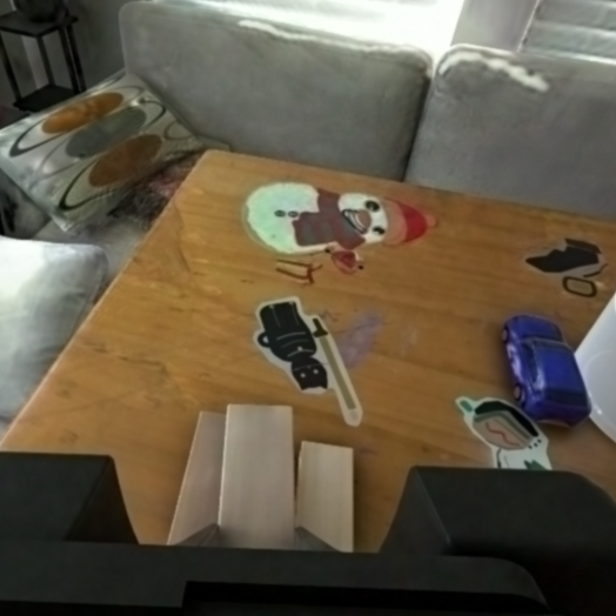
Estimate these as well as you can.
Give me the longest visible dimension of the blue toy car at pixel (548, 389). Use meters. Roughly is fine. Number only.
0.07

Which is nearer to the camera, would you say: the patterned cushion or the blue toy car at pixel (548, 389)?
blue toy car

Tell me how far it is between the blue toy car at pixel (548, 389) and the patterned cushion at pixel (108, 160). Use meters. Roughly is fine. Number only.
1.10

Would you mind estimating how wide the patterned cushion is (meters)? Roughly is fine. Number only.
0.27

